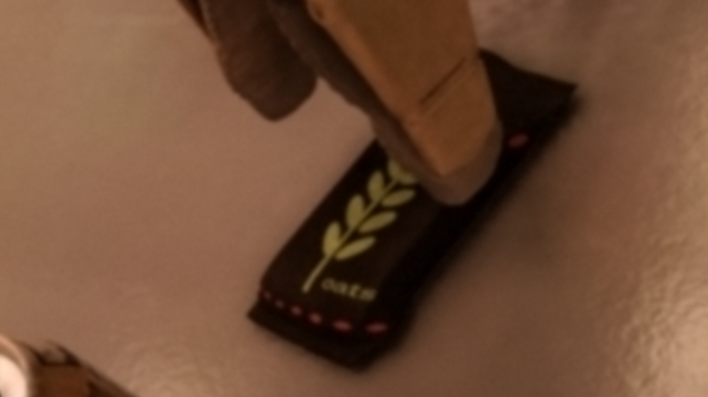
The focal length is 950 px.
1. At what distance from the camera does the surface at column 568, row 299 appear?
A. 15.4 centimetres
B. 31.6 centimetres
B
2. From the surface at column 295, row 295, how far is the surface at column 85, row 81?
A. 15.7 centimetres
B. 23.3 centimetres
B
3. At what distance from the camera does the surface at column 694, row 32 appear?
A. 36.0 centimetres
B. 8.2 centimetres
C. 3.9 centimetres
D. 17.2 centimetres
A
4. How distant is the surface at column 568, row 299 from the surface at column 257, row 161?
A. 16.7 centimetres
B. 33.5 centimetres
A
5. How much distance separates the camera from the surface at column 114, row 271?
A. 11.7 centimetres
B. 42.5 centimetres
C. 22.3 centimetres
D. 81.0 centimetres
B
